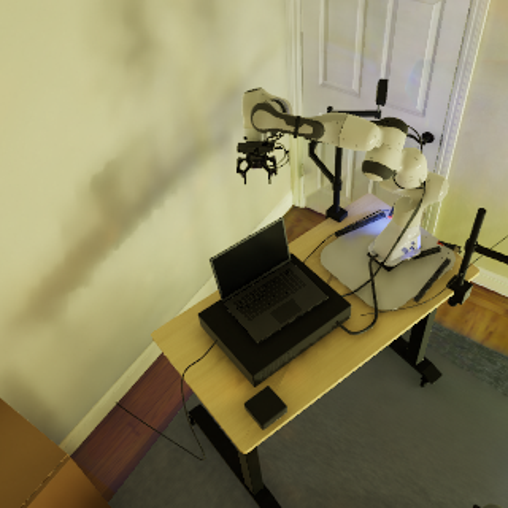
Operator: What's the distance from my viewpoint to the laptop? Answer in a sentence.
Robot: From the lens, the laptop is about 2.22 metres away.
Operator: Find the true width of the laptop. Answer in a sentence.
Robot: Edge to edge, the laptop spans 0.34 metres.
